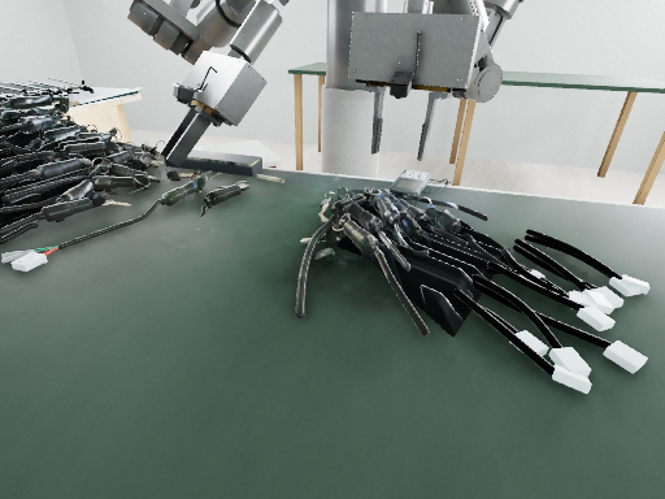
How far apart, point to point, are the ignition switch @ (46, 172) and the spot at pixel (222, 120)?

25.7 cm

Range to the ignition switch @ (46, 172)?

54.6 cm

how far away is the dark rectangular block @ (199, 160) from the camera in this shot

71.7 cm

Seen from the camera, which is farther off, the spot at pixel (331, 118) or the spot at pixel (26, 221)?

the spot at pixel (331, 118)

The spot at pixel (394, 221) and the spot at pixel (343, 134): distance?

54.4 cm

